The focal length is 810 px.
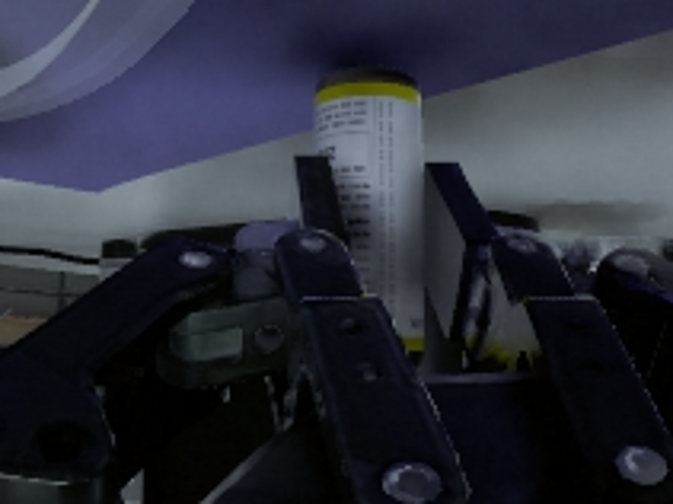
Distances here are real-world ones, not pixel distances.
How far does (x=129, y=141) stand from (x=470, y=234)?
0.155 m

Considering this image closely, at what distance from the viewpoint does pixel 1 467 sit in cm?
7.8

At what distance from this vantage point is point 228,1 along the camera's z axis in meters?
0.147

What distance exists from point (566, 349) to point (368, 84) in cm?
8.3

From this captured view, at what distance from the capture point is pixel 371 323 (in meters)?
0.103

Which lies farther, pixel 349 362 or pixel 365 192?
pixel 365 192

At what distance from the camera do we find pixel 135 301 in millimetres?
110

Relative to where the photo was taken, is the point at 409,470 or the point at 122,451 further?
the point at 122,451

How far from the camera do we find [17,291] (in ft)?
4.750

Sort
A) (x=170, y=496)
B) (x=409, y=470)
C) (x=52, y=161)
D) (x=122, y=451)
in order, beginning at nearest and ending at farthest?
(x=409, y=470) → (x=122, y=451) → (x=52, y=161) → (x=170, y=496)

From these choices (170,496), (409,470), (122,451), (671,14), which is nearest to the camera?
(409,470)

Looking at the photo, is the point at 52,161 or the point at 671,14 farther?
the point at 52,161

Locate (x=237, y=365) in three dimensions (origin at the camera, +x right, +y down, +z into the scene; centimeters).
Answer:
(-1.5, 1.8, 12.7)

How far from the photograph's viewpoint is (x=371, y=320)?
0.104 metres

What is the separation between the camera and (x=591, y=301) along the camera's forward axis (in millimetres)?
112

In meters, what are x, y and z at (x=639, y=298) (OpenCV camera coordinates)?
(0.049, 0.009, 0.126)

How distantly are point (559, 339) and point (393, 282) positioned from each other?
0.203ft

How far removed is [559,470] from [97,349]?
0.190 feet

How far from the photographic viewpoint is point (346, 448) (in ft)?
0.272

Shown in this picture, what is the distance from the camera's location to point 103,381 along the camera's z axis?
0.325 feet

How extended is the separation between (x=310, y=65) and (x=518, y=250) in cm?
7.6

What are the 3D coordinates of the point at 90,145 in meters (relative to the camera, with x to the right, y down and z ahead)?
(-0.084, -0.036, 0.268)

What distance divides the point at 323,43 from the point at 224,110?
2.40 inches
